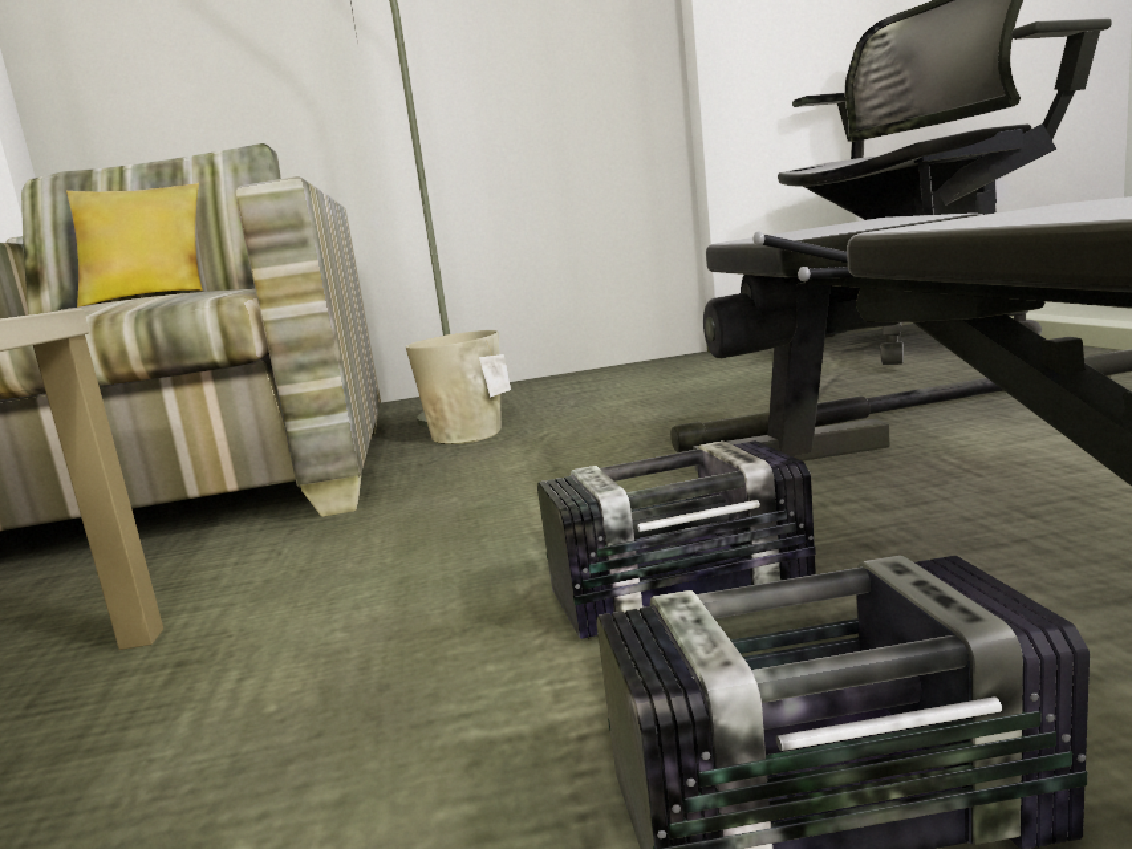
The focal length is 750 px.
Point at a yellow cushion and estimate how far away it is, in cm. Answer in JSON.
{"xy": [130, 258], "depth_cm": 157.5}
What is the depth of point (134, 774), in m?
0.719
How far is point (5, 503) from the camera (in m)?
1.322
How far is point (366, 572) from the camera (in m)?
1.121
